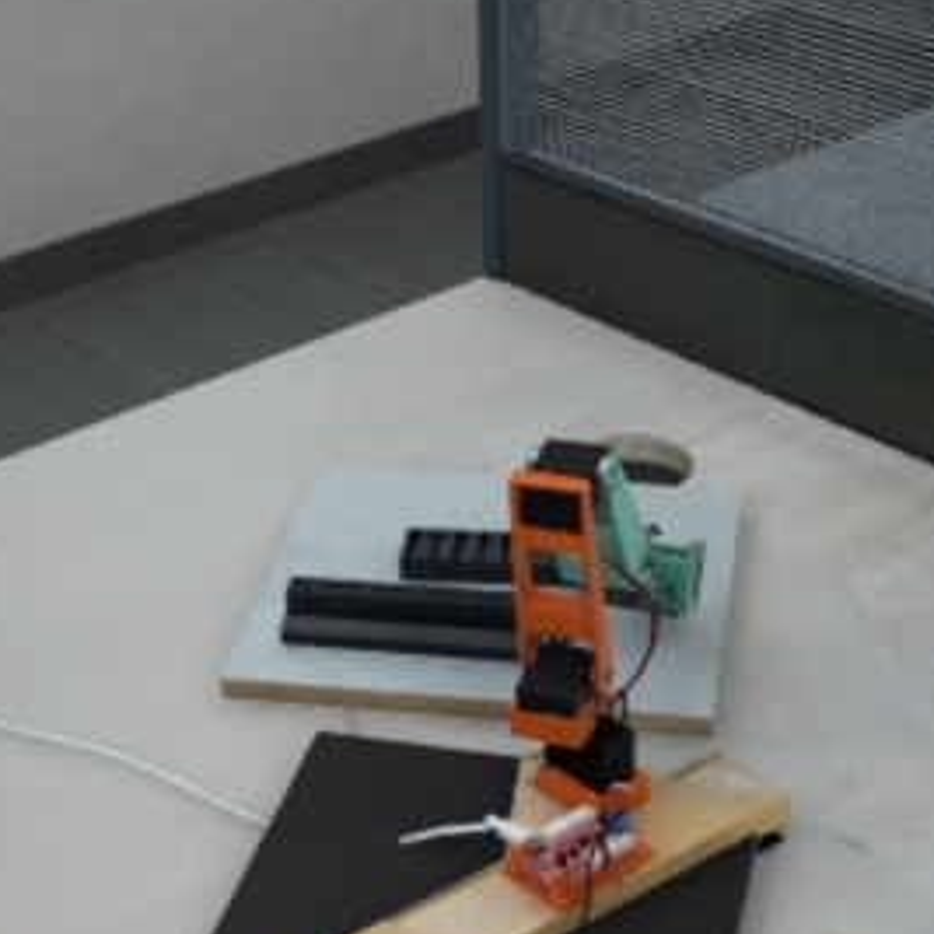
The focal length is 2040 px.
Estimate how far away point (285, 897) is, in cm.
103.6
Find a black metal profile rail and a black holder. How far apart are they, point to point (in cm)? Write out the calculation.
Black metal profile rail: at (414, 631), depth ≈ 121.7 cm
Black holder: at (435, 543), depth ≈ 131.2 cm
Gap across the image ≈ 5.6 cm
Depth gap = 131.2 − 121.7 = 9.5 cm
Straight-line distance = √(gap across the image² + depth gap²) = √(5.6² + 9.5²) = 11.0 cm
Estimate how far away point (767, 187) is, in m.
1.459
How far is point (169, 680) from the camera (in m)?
1.238
